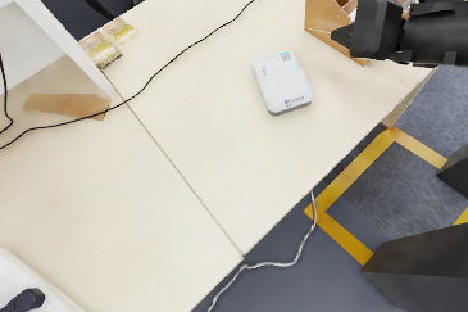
Question: In the real world, how wide is the light grey box @ (286,84)?
Answer: 8.9 centimeters

Question: How much distance separates the camera from the light grey box @ (286,84)?
Answer: 49.2 centimeters

Question: Along the viewing direction, how far away is the card @ (122,36)?
Answer: 63.5 centimeters

